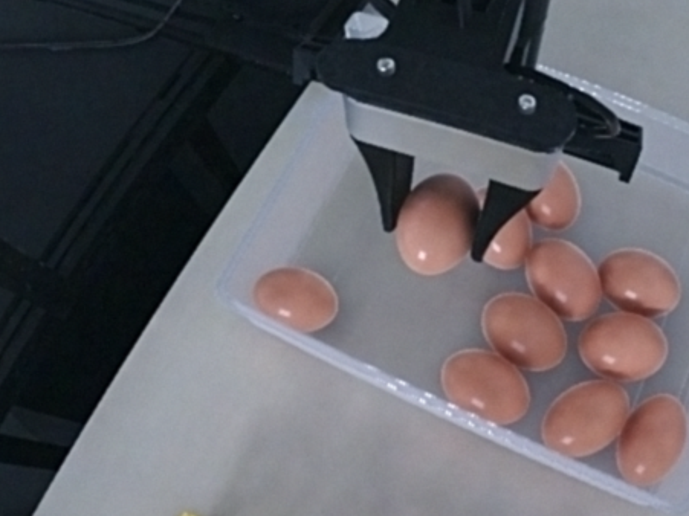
In camera coordinates, the brown egg at (442, 220) has a depth of 28.9 centimetres.
In this image, the depth of the spot at pixel (148, 12) is roughly 54.1 centimetres.
Comparing the spot at pixel (52, 220) and the spot at pixel (155, 440), the more distant object is the spot at pixel (52, 220).
Seen from the camera, the spot at pixel (501, 240) lies at a depth of 37.0 centimetres.
